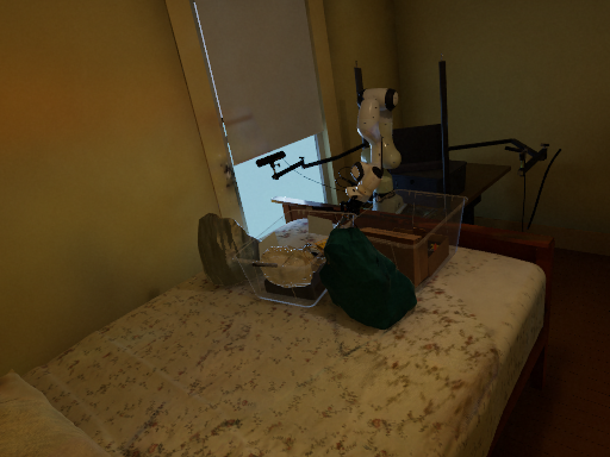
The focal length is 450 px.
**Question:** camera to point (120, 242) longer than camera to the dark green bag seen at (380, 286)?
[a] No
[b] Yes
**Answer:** [b]

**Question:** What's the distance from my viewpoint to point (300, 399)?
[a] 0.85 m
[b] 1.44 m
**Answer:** [b]

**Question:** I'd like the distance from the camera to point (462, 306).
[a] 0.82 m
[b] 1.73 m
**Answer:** [b]

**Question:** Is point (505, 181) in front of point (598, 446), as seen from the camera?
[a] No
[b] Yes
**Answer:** [a]

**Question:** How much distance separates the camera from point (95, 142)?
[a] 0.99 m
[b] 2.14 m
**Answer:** [b]

